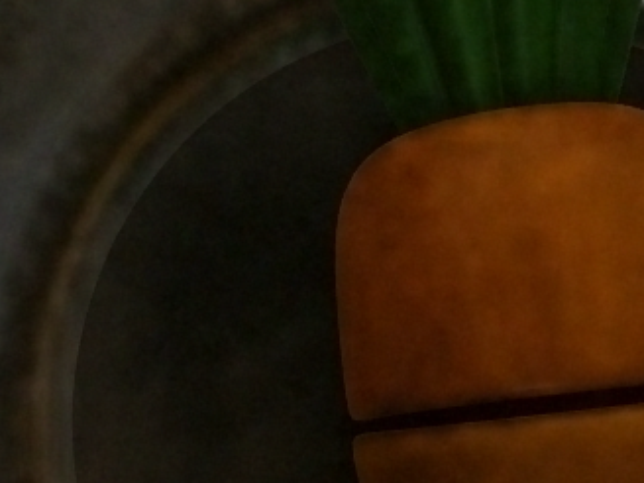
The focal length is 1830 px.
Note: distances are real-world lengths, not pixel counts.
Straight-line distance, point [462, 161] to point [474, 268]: 1 cm.
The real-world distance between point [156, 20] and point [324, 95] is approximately 2 cm.
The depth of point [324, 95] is 20 cm.
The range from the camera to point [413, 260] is 16 cm.
